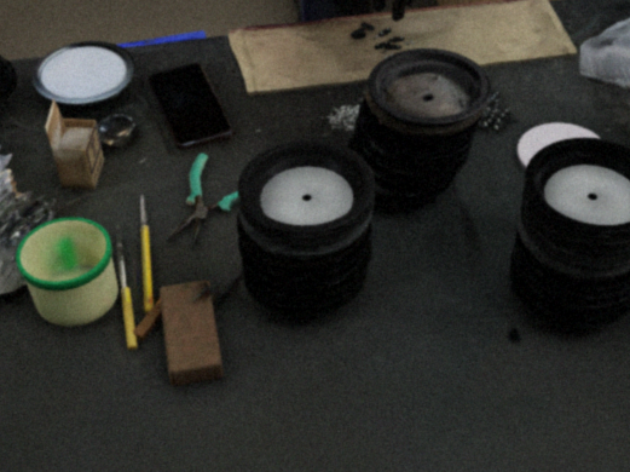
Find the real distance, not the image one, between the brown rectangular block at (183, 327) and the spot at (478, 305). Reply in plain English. Estimated: 12.7 inches.
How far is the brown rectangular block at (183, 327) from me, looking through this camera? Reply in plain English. Looks like 42.0 inches.
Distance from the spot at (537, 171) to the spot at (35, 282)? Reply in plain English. Looks like 20.9 inches.
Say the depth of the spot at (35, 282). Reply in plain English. About 41.5 inches from the camera.
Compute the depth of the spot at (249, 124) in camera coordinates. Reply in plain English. About 52.9 inches from the camera.
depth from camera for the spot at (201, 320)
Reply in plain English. Its depth is about 42.2 inches.
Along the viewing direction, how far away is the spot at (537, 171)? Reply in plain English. I'd estimate 40.2 inches.
